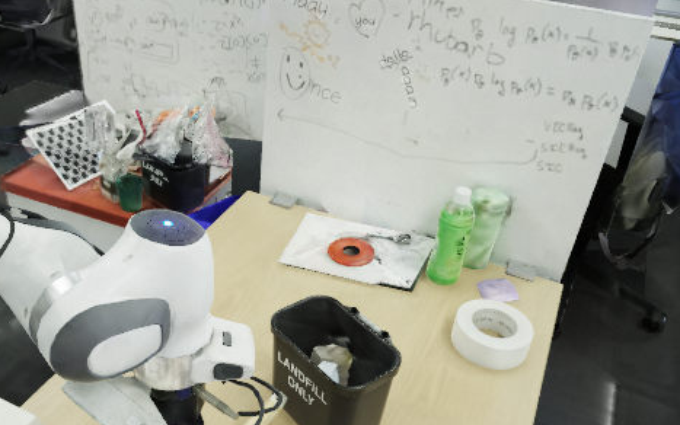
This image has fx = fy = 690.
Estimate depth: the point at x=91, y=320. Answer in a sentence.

The range from the camera to the point at x=91, y=320 is 0.6 m.

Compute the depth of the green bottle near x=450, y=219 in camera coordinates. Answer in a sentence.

From the lens, the green bottle near x=450, y=219 is about 1.3 m away.

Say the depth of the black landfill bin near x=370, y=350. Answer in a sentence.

From the viewpoint of this photo, the black landfill bin near x=370, y=350 is 1.1 m away.

